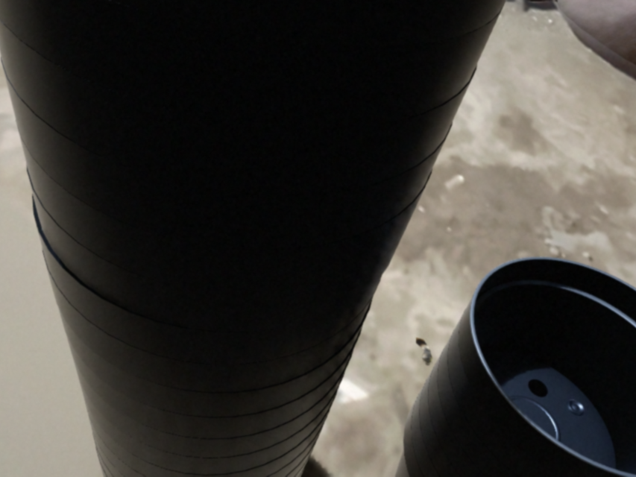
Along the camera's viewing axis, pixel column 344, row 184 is 13.5 centimetres out.
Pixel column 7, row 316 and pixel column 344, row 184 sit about 45.4 centimetres from each other.
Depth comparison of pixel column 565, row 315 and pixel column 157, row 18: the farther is pixel column 565, row 315.
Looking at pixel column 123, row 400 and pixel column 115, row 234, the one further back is pixel column 123, row 400.
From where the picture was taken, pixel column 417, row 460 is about 35.7 centimetres away.
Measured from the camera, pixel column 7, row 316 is 48.0 centimetres away.
